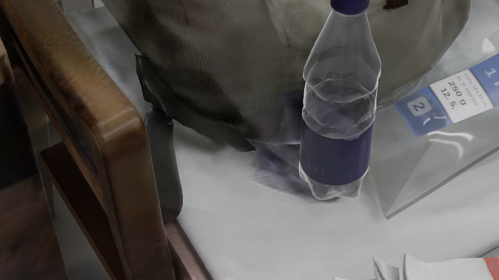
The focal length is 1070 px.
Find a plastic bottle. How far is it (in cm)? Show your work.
Location: (340, 68)
Edges: (303, 100), (376, 105)
Size in the image = sqrt((376 - 303)^2 + (105 - 100)^2) = 73 px
Actual size ≈ 6.0 cm
Depth = focal length * actual size / size in the image = 1070 * 6.0 / 73 = 87.9 cm
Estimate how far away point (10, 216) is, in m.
1.029
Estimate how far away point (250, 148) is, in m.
0.959
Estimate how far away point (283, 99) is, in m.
0.937
